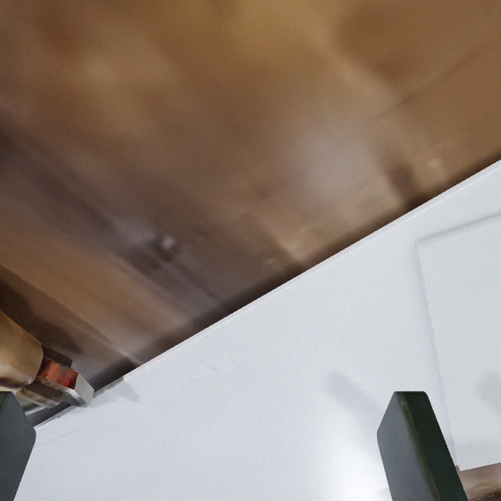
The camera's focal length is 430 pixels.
The surface at (468, 264) lies roughly 15.0 centimeters from the fingertips.
Laterally, the surface at (283, 231) lies away from the gripper tips by 2.9 centimeters right.
From the hand's current position, the surface at (487, 89) is to the right.
Counting only the direction the gripper points, the surface at (487, 89) is ahead of the jaw tips by 9.2 centimeters.
